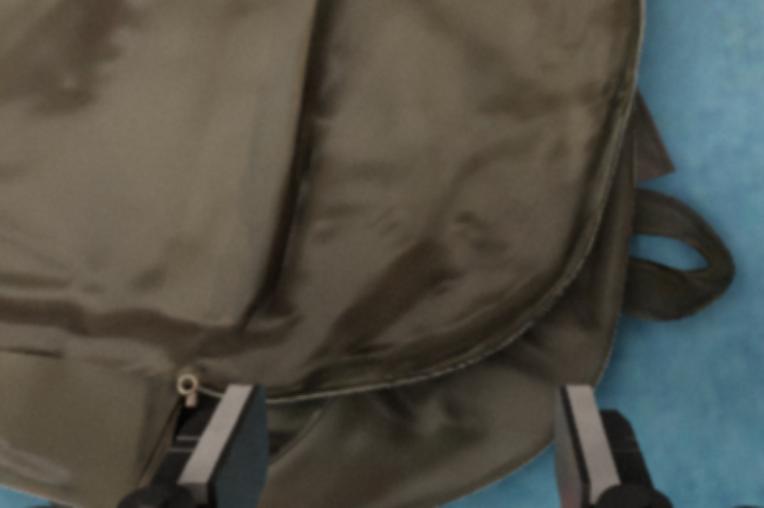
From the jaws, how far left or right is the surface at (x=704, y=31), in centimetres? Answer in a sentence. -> Compared with the fingertips, the surface at (x=704, y=31) sits off to the side by 12.8 cm right.
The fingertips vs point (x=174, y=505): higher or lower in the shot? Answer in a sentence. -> In the shot, the fingertips appear higher than point (x=174, y=505).
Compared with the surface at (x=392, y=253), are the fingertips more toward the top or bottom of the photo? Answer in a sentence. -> The fingertips are nearer the bottom of the photo than the surface at (x=392, y=253).
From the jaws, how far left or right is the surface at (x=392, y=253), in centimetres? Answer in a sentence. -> Compared with the fingertips, the surface at (x=392, y=253) sits off to the side by 1.8 cm left.
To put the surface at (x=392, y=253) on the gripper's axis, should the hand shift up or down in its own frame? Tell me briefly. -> It's down in the gripper's frame.
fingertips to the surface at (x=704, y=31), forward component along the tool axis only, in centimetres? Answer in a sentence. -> The forward distance from the fingertips along the tool axis to the surface at (x=704, y=31) is 25.9 cm.
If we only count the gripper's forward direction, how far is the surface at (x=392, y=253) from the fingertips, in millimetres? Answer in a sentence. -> The forward distance from the fingertips along the tool axis to the surface at (x=392, y=253) is 186 mm.
